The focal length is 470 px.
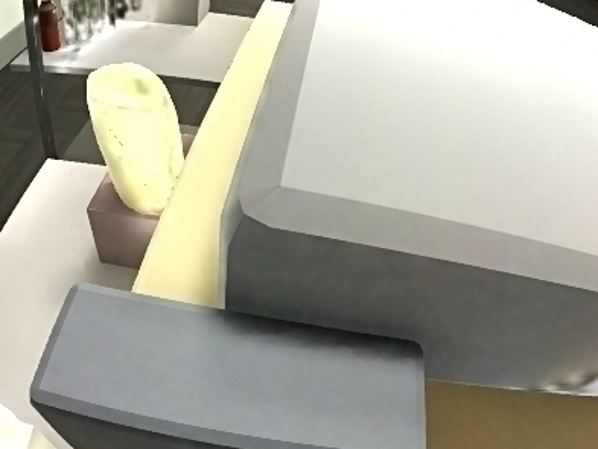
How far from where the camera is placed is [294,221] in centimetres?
7.9

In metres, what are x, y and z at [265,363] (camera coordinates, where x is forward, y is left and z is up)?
(0.080, 0.006, -0.024)

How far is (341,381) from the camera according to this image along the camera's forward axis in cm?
8.0

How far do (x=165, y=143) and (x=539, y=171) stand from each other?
29.7cm

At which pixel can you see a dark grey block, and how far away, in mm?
(288, 410), 75 mm

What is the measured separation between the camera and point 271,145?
0.091m

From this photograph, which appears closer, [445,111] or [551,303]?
[551,303]

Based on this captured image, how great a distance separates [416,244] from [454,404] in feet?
0.190

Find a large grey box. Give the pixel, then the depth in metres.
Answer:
(455,122), 0.107 metres

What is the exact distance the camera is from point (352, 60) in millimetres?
120

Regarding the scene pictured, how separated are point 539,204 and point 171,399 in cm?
8.3

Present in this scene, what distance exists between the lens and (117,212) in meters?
0.403

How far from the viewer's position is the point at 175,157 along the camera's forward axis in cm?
36.7

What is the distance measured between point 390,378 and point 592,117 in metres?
0.114

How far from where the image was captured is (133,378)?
7.4 centimetres

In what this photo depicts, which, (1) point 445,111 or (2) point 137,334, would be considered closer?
(2) point 137,334

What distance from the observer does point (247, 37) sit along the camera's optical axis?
23.6cm

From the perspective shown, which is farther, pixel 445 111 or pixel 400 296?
pixel 445 111

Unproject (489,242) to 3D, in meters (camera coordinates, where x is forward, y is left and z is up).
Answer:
(0.082, -0.035, -0.003)
